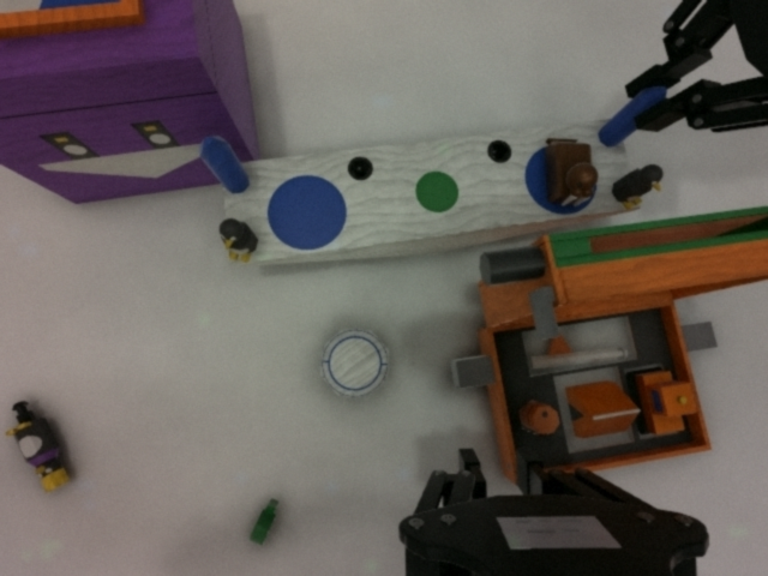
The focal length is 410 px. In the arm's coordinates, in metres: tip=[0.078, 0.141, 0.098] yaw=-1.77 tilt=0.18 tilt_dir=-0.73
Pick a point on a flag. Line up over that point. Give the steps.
Flag: at (558, 347)
Going straight down, the gripper lands at: (463, 439)
Error right in the image ≈ 0.059 m
Error up in the image ≈ 0.055 m
Image right, in the arm's axes = (cos(yaw), sin(yaw)) = (cos(-1.77), sin(-1.77)) = (-0.198, -0.980)
Image up, in the arm's axes = (-sin(yaw), cos(yaw)) = (0.980, -0.198)
Move = error right · image right + error up · image up = 0.059 · (-0.198, -0.980) + 0.055 · (0.980, -0.198) = (0.042, -0.069) m
Target = tip + move = (0.078, 0.141) + (0.042, -0.069) = (0.120, 0.072) m
Distance to move = √(0.042² + (-0.069)²) = 0.081 m
Already lined up (within 0.02 m)? 0.081 ≥ 0.02, so no
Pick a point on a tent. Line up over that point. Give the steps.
Tent: at (600, 411)
Going straight down, the gripper lands at: (463, 439)
Error right in the image ≈ 0.072 m
Error up in the image ≈ 0.020 m
Image right, in the arm's axes = (cos(yaw), sin(yaw)) = (cos(-1.77), sin(-1.77)) = (-0.198, -0.980)
Image up, in the arm's axes = (-sin(yaw), cos(yaw)) = (0.980, -0.198)
Move = error right · image right + error up · image up = 0.072 · (-0.198, -0.980) + 0.020 · (0.980, -0.198) = (0.005, -0.075) m
Target = tip + move = (0.078, 0.141) + (0.005, -0.075) = (0.083, 0.066) m
Distance to move = √(0.005² + (-0.075)²) = 0.075 m
Already lined up (within 0.02 m)? 0.075 ≥ 0.02, so no
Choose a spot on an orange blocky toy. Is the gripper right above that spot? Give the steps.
Orange blocky toy: at (645, 385)
Going straight down, the gripper lands at: (463, 439)
Error right in the image ≈ 0.105 m
Error up in the image ≈ 0.031 m
Image right, in the arm's axes = (cos(yaw), sin(yaw)) = (cos(-1.77), sin(-1.77)) = (-0.198, -0.980)
Image up, in the arm's axes = (-sin(yaw), cos(yaw)) = (0.980, -0.198)
Move = error right · image right + error up · image up = 0.105 · (-0.198, -0.980) + 0.031 · (0.980, -0.198) = (0.010, -0.109) m
Target = tip + move = (0.078, 0.141) + (0.010, -0.109) = (0.088, 0.032) m
Distance to move = √(0.010² + (-0.109)²) = 0.109 m
Lined up (within 0.02 m)? 0.109 ≥ 0.02, so no
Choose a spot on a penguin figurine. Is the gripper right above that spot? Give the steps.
Penguin figurine: at (27, 437)
Going straight down, the gripper lands at: (463, 439)
Error right in the image ≈ -0.240 m
Error up in the image ≈ 0.012 m
Image right, in the arm's axes = (cos(yaw), sin(yaw)) = (cos(-1.77), sin(-1.77)) = (-0.198, -0.980)
Image up, in the arm's axes = (-sin(yaw), cos(yaw)) = (0.980, -0.198)
Move = error right · image right + error up · image up = -0.240 · (-0.198, -0.980) + 0.012 · (0.980, -0.198) = (0.059, 0.233) m
Target = tip + move = (0.078, 0.141) + (0.059, 0.233) = (0.137, 0.374) m
Distance to move = √(0.059² + 0.233²) = 0.240 m
Lined up (within 0.02 m)? 0.240 ≥ 0.02, so no
